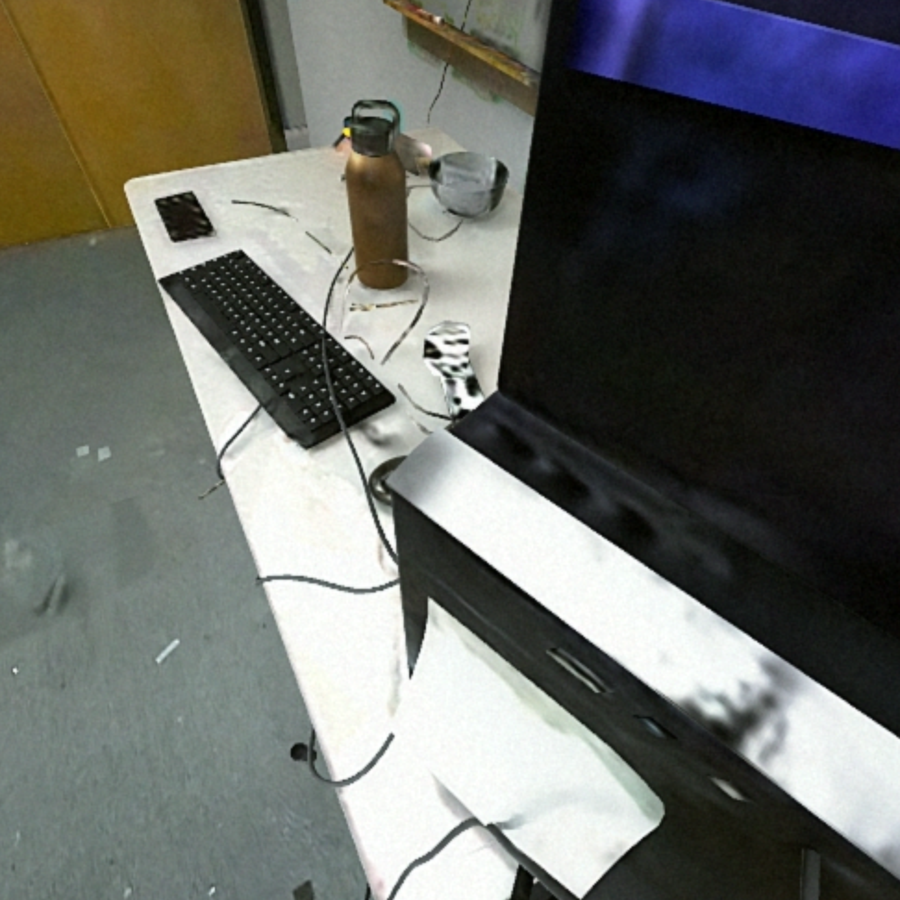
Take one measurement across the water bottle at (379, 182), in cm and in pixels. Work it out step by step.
Actual size ≈ 8.4 cm
Edges: (346, 186), (405, 180)
Size in pixels = √((405 − 346)² + (186 − 180)²) = 59 px
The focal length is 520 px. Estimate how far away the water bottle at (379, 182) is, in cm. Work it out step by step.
Depth = focal length × actual size ÷ size in pixels = 520 × 8.4 ÷ 59 = 74.0 cm
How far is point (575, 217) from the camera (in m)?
0.091
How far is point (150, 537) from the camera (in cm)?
133.7
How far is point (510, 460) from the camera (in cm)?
12.4
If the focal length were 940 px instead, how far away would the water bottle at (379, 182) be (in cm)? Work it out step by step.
Depth = focal length × actual size ÷ size in pixels = 940 × 8.4 ÷ 59 = 133.8 cm
